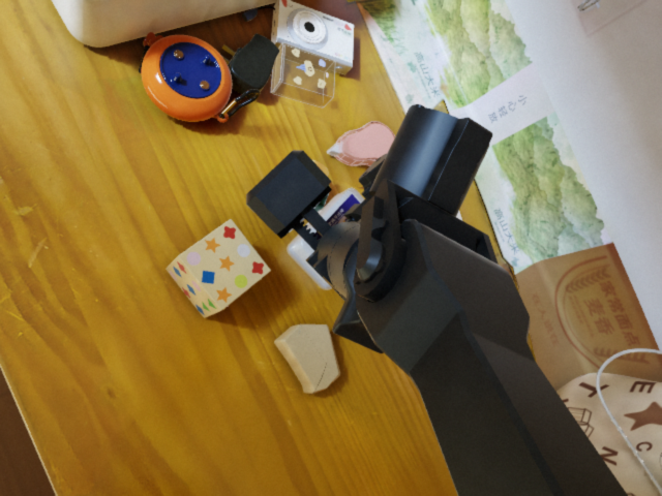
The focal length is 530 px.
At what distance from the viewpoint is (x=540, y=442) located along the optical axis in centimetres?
15.9

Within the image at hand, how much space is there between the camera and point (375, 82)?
619mm

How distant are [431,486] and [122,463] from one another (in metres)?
0.303

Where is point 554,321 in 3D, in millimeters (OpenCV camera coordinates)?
(284, 94, 665)

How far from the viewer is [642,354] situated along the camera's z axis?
0.604 m

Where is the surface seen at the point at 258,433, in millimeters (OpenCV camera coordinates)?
(-65, 166, 469)

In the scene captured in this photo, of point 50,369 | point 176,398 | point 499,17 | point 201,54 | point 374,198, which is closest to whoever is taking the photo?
point 374,198

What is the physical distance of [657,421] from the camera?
0.511m

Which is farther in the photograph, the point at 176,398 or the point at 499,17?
the point at 499,17

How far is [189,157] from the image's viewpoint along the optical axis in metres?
0.496

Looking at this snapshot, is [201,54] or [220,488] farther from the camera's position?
[201,54]

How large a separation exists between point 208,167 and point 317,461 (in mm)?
294

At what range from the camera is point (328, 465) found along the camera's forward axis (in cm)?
49.2

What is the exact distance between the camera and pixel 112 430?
1.372ft

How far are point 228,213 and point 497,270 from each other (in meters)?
0.302

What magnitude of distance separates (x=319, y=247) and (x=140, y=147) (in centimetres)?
19.9

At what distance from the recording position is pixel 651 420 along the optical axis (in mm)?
518
